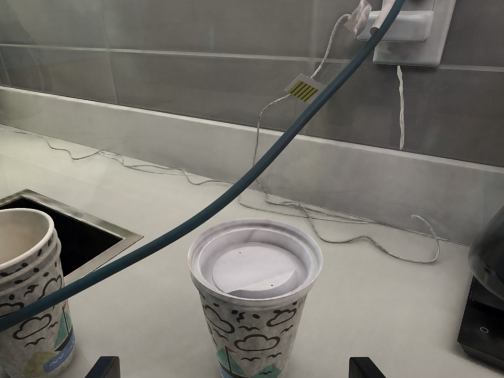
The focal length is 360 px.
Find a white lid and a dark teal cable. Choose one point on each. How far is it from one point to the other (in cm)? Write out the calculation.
White lid: at (226, 252), depth ~ 28.1 cm
Dark teal cable: at (14, 318), depth ~ 23.5 cm
Offset across the image ~ 14.6 cm
Depth offset = 28.1 - 23.5 = 4.6 cm
Straight-line distance = sqrt(offset across the image**2 + depth offset**2) = sqrt(14.6**2 + 4.6**2) = 15.3 cm
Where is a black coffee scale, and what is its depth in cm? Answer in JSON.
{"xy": [500, 336], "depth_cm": 30.9}
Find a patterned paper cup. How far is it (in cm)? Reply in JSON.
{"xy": [244, 330], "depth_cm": 23.4}
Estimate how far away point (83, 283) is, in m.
0.247
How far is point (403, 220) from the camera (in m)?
0.478
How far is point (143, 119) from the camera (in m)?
0.673
